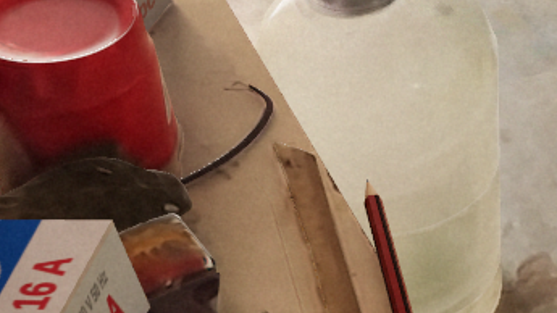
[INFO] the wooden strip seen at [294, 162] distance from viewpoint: 0.71 metres
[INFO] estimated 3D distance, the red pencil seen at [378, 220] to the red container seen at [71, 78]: 0.14 metres
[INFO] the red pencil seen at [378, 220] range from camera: 0.66 metres
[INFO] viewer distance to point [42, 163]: 0.67 metres
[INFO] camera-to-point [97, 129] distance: 0.67 metres
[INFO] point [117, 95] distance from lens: 0.67 metres
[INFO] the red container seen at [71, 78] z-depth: 0.65 metres
